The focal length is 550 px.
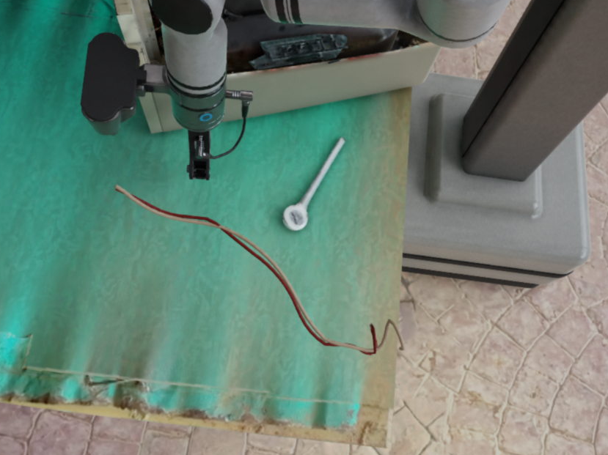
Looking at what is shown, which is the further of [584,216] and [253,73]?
[584,216]

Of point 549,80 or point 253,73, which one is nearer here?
point 253,73

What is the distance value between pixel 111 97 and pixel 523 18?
81.0 cm

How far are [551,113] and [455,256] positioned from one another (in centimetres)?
43.0

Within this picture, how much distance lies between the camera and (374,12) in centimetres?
40.9

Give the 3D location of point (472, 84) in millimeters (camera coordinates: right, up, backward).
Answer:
(444, 376, -1427)

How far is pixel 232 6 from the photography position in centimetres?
71.9

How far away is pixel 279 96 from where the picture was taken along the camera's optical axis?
78.9cm

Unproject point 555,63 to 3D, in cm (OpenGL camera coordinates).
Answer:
(42.2, 27.6, -90.6)

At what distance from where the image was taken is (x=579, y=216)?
129.8cm

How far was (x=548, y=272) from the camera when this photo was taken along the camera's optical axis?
4.429 ft

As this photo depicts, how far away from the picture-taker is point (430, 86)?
1417 millimetres

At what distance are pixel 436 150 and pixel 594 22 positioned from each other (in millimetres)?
522

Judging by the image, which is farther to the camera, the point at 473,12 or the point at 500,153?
the point at 500,153

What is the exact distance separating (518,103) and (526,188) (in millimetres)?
319

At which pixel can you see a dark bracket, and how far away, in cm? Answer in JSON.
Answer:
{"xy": [331, 48], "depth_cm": 73.5}

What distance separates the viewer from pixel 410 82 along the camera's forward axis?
2.779 ft

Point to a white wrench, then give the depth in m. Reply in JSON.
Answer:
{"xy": [290, 219], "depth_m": 0.754}

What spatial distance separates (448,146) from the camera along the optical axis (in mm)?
1305
